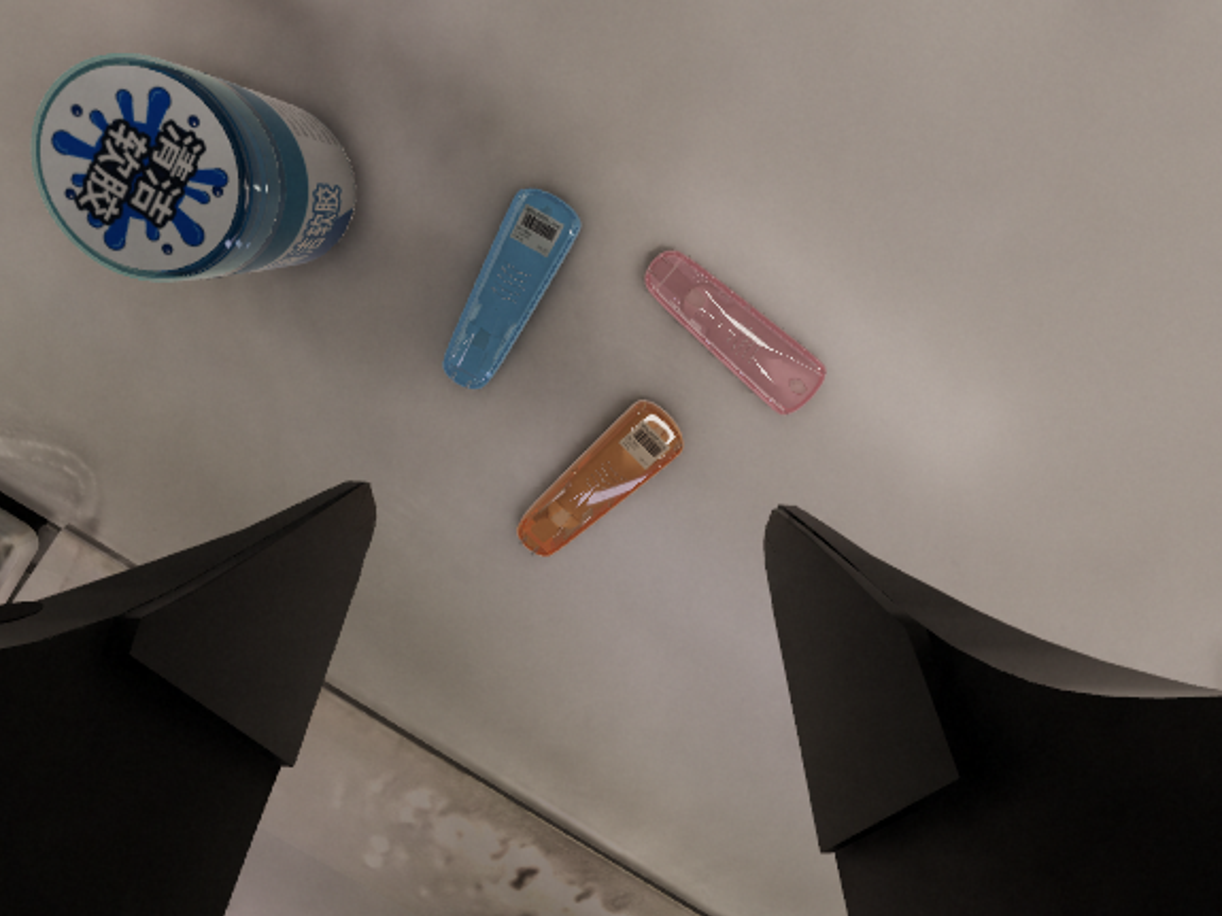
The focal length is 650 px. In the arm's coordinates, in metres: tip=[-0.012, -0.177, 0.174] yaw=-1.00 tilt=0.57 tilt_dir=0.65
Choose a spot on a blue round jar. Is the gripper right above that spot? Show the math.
Blue round jar: pixel (307, 143)
Spot straight below the gripper: (608, 353)
Gap right in the image: about -0.109 m
Gap up in the image: about 0.074 m
Image right, in the arm's axes = (cos(yaw), sin(yaw)) = (cos(-1.00), sin(-1.00)) = (0.540, -0.841)
Image up, in the arm's axes = (-sin(yaw), cos(yaw)) = (0.841, 0.540)
Move = gap right * image right + gap up * image up = -0.109 * (0.540, -0.841) + 0.074 * (0.841, 0.540) = (0.003, 0.132) m
New position = tip + move = (-0.012, -0.177) + (0.003, 0.132) = (-0.009, -0.045) m
Length of the move = sqrt(0.003^2 + 0.132^2) = 0.132 m
Lined up (within 0.02 m)? 0.132 >= 0.02, so no
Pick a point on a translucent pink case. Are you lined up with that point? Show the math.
Translucent pink case: pixel (742, 326)
Spot straight below the gripper: (608, 353)
Gap right in the image: about 0.054 m
Gap up in the image: about 0.018 m
Image right, in the arm's axes = (cos(yaw), sin(yaw)) = (cos(-1.00), sin(-1.00)) = (0.540, -0.841)
Image up, in the arm's axes = (-sin(yaw), cos(yaw)) = (0.841, 0.540)
Move = gap right * image right + gap up * image up = 0.054 * (0.540, -0.841) + 0.018 * (0.841, 0.540) = (0.044, -0.036) m
New position = tip + move = (-0.012, -0.177) + (0.044, -0.036) = (0.032, -0.213) m
Length of the move = sqrt(0.044^2 + (-0.036)^2) = 0.057 m
Lined up (within 0.02 m)? 0.057 >= 0.02, so no
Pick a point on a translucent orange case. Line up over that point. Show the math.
Translucent orange case: pixel (634, 455)
Spot straight below the gripper: (608, 353)
Gap right in the image: about 0.014 m
Gap up in the image: about -0.041 m
Image right, in the arm's axes = (cos(yaw), sin(yaw)) = (cos(-1.00), sin(-1.00)) = (0.540, -0.841)
Image up, in the arm's axes = (-sin(yaw), cos(yaw)) = (0.841, 0.540)
Move = gap right * image right + gap up * image up = 0.014 * (0.540, -0.841) + (-0.041) * (0.841, 0.540) = (-0.027, -0.034) m
New position = tip + move = (-0.012, -0.177) + (-0.027, -0.034) = (-0.039, -0.211) m
Length of the move = sqrt((-0.027)^2 + (-0.034)^2) = 0.043 m
Lined up before the move (within 0.02 m)? 0.043 >= 0.02, so no
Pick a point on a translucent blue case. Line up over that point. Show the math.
Translucent blue case: pixel (538, 251)
Spot straight below the gripper: (608, 353)
Gap right in the image: about -0.029 m
Gap up in the image: about 0.041 m
Image right, in the arm's axes = (cos(yaw), sin(yaw)) = (cos(-1.00), sin(-1.00)) = (0.540, -0.841)
Image up, in the arm's axes = (-sin(yaw), cos(yaw)) = (0.841, 0.540)
Move = gap right * image right + gap up * image up = -0.029 * (0.540, -0.841) + 0.041 * (0.841, 0.540) = (0.019, 0.047) m
New position = tip + move = (-0.012, -0.177) + (0.019, 0.047) = (0.007, -0.130) m
Length of the move = sqrt(0.019^2 + 0.047^2) = 0.051 m
Lined up before the move (within 0.02 m)? 0.051 >= 0.02, so no
